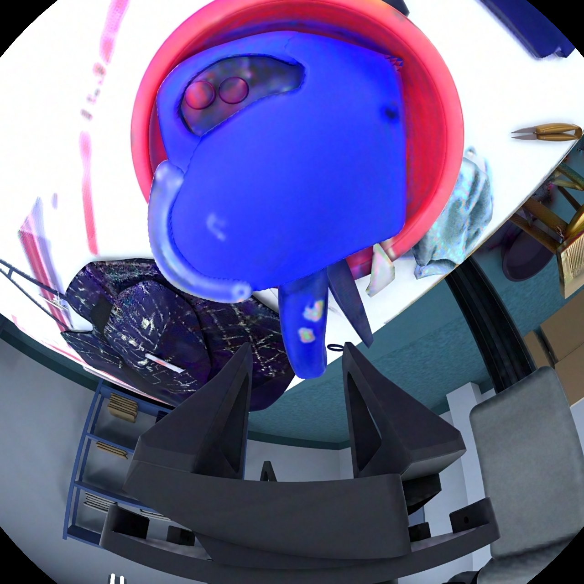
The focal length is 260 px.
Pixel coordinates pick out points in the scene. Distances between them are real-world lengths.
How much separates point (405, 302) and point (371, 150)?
0.20 meters

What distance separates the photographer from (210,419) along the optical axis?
0.218 ft

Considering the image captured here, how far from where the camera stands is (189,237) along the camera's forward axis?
0.11m

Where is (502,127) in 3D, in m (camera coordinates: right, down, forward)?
(0.163, -0.128, 0.124)

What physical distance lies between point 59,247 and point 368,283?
1.134 feet

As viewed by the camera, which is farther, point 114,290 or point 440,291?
point 440,291

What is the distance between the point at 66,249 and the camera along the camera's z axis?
0.21 metres

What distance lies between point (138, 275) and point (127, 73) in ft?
0.60

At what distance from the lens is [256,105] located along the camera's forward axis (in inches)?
3.54

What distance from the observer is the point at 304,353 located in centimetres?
16.6

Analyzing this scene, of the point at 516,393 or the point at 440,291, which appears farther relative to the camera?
the point at 440,291

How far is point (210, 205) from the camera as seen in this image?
0.11m

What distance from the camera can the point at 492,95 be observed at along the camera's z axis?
108 mm

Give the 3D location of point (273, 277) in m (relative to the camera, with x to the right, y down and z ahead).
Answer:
(-0.009, -0.008, 0.131)

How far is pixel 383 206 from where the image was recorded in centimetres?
12.3

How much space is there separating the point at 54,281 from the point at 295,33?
0.38 meters

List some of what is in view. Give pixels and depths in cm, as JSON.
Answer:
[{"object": "wooden stool", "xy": [547, 217], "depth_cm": 46.1}, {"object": "thread snips", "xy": [538, 135], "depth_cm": 11.2}]

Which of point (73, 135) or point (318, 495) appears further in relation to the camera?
point (73, 135)
